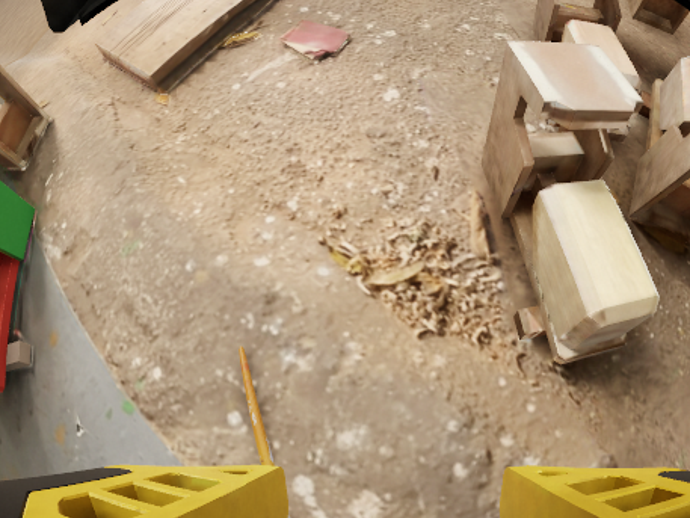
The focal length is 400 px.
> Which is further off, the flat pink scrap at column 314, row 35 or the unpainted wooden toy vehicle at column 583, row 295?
flat pink scrap
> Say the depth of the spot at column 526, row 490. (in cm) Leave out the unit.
6.0
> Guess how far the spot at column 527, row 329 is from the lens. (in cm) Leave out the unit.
32.7
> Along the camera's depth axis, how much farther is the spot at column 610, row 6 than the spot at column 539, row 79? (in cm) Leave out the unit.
12.0
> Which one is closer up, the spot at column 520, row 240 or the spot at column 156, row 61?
spot at column 520, row 240
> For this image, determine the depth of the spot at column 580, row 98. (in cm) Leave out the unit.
24.0
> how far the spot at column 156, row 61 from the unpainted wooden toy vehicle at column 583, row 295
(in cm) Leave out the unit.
58.5
